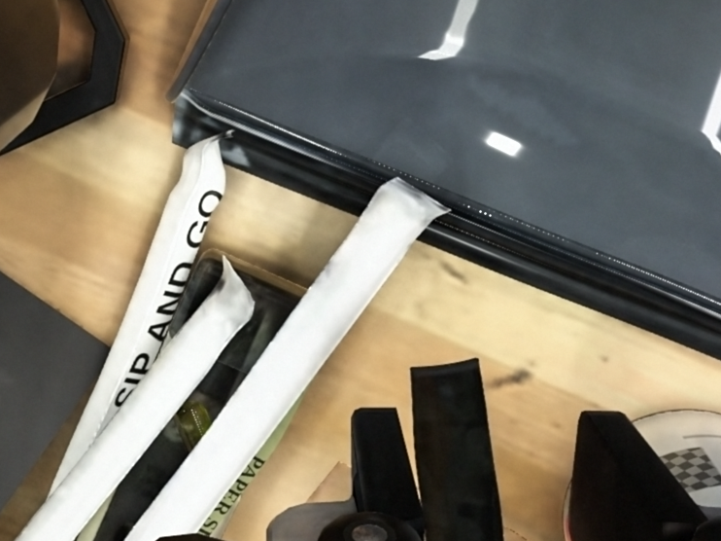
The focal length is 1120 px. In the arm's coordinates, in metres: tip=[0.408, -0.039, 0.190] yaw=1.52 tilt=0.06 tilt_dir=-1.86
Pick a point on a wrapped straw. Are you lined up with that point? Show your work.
Wrapped straw: pixel (224, 303)
Where the gripper would land: (418, 228)
Error right in the image: about -0.055 m
Error up in the image: about -0.021 m
Image right, in the arm's axes = (cos(yaw), sin(yaw)) = (cos(1.52), sin(1.52)) = (0.051, 0.999)
Image up, in the arm's axes = (-sin(yaw), cos(yaw)) = (-0.999, 0.051)
Move = error right * image right + error up * image up = -0.055 * (0.051, 0.999) + (-0.021) * (-0.999, 0.051) = (0.018, -0.056) m
New position = tip + move = (0.408, -0.039) + (0.018, -0.056) = (0.426, -0.095) m
Distance to move = sqrt(0.018^2 + (-0.056)^2) = 0.059 m
Lined up (within 0.02 m)? 0.059 >= 0.02, so no
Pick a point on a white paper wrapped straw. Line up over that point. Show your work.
White paper wrapped straw: pixel (231, 468)
Where the gripper would land: (418, 228)
Error right in the image: about -0.053 m
Error up in the image: about -0.075 m
Image right, in the arm's axes = (cos(yaw), sin(yaw)) = (cos(1.52), sin(1.52)) = (0.051, 0.999)
Image up, in the arm's axes = (-sin(yaw), cos(yaw)) = (-0.999, 0.051)
Move = error right * image right + error up * image up = -0.053 * (0.051, 0.999) + (-0.075) * (-0.999, 0.051) = (0.072, -0.057) m
New position = tip + move = (0.408, -0.039) + (0.072, -0.057) = (0.480, -0.096) m
Distance to move = sqrt(0.072^2 + (-0.057)^2) = 0.092 m
Lined up to begin with (within 0.02 m)? 0.092 >= 0.02, so no
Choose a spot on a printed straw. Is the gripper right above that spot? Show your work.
Printed straw: pixel (200, 177)
Where the gripper would land: (418, 228)
Error right in the image: about -0.064 m
Error up in the image: about 0.012 m
Image right, in the arm's axes = (cos(yaw), sin(yaw)) = (cos(1.52), sin(1.52)) = (0.051, 0.999)
Image up, in the arm's axes = (-sin(yaw), cos(yaw)) = (-0.999, 0.051)
Move = error right * image right + error up * image up = -0.064 * (0.051, 0.999) + 0.012 * (-0.999, 0.051) = (-0.015, -0.063) m
New position = tip + move = (0.408, -0.039) + (-0.015, -0.063) = (0.393, -0.102) m
Distance to move = sqrt((-0.015)^2 + (-0.063)^2) = 0.065 m
Lined up (within 0.02 m)? 0.065 >= 0.02, so no
